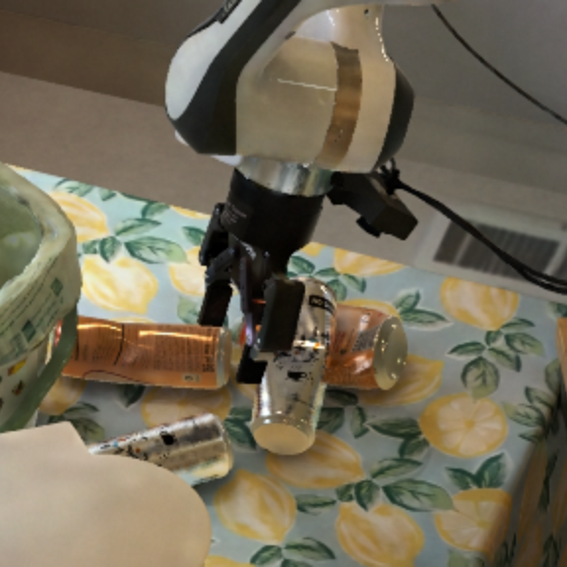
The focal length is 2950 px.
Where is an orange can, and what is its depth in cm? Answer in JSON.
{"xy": [168, 353], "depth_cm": 255.8}
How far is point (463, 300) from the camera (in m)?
2.669
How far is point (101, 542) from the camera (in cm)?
202.2
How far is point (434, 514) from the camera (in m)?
2.469
